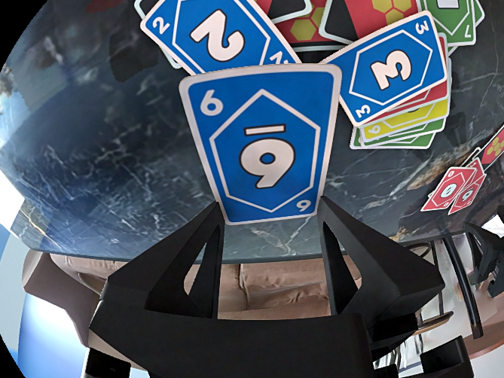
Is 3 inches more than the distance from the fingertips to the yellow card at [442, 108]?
No.
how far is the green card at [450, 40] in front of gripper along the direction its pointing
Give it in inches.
Looks like 1.5 inches.
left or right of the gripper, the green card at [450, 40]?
Hmm, right.
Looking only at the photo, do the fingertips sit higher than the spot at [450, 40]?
No.
